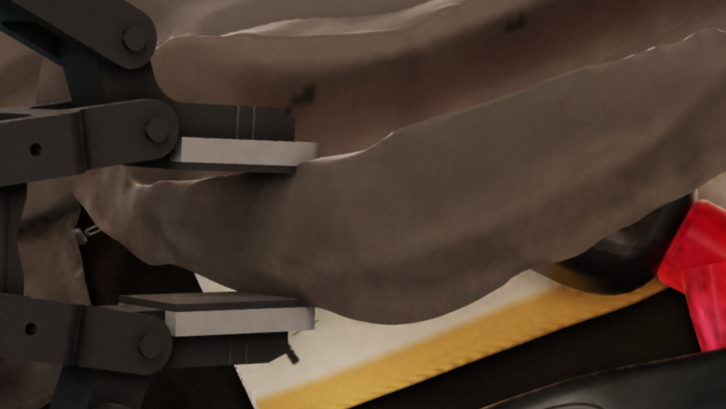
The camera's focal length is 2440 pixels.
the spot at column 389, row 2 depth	60.5 centimeters.
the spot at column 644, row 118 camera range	46.2 centimeters.
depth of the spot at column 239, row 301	50.5 centimeters.
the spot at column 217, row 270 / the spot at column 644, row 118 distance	11.5 centimeters.
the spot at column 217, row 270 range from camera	53.3 centimeters.
